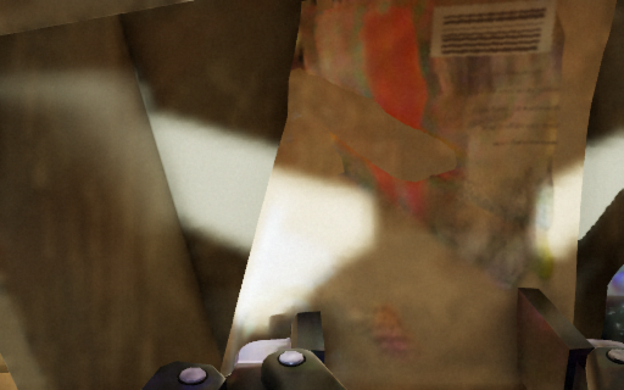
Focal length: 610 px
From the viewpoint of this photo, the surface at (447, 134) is 15.1 cm away.
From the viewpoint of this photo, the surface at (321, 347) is 12.8 cm away.
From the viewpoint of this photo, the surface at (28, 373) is 12.3 cm away.
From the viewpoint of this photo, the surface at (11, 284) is 11.7 cm away.
